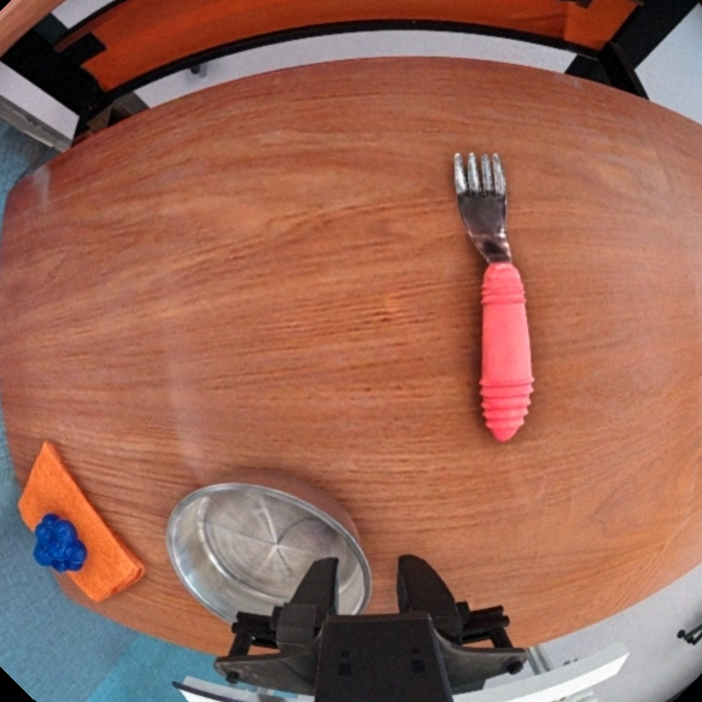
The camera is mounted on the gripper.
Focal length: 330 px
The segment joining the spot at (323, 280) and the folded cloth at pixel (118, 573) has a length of 23.5 centimeters.
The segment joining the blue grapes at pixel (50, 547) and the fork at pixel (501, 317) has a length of 30.1 centimeters.
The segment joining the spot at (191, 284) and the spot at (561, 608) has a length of 30.3 centimeters.
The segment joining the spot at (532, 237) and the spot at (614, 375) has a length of 8.6 centimeters.
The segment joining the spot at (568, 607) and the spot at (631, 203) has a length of 26.3 centimeters.
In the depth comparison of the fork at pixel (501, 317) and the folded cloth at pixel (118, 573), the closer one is the fork.
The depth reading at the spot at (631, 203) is 13.0 centimeters.
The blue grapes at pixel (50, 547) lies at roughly 13.0 centimeters from the camera.
